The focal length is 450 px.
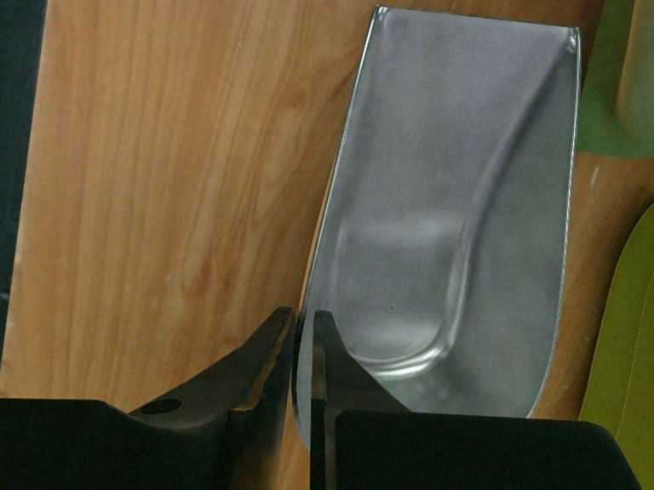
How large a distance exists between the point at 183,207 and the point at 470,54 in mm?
100

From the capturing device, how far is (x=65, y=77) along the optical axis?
13.1 cm

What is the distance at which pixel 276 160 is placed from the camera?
15.7 centimetres

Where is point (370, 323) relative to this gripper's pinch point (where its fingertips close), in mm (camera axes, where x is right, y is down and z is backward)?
(22, 11, -27)

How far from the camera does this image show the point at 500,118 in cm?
12.9

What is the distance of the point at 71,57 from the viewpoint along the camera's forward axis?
0.130m

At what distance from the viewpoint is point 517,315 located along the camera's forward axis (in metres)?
0.150

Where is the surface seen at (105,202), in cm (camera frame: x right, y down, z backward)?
(-7.1, -1.4, -14.6)

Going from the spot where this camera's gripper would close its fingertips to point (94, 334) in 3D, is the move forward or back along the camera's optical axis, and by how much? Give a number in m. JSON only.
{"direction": "forward", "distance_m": 0.020}

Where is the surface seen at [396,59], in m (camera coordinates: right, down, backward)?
(0.017, -0.045, -0.111)

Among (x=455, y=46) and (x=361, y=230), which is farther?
(x=361, y=230)

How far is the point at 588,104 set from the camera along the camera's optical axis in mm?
170

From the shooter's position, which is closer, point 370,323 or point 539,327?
point 539,327

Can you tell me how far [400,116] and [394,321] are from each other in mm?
77

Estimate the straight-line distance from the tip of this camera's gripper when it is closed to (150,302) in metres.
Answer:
0.060

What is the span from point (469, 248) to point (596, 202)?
0.087 meters

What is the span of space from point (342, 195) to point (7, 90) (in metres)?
0.105

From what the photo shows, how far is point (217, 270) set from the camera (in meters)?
0.164

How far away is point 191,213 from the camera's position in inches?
6.10

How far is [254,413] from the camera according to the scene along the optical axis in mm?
75

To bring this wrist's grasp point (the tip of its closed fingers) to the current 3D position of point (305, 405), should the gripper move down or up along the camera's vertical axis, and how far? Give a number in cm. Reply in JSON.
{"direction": "down", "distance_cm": 3.3}

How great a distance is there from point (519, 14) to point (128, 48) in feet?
0.440

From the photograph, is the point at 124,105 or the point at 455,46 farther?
the point at 124,105

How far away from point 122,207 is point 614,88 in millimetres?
173

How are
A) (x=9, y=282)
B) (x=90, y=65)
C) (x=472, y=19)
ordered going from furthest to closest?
(x=9, y=282)
(x=90, y=65)
(x=472, y=19)

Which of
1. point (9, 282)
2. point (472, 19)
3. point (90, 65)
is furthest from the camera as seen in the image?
point (9, 282)

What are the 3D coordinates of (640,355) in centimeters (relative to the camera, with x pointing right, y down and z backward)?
(13.8, 4.8, -20.0)
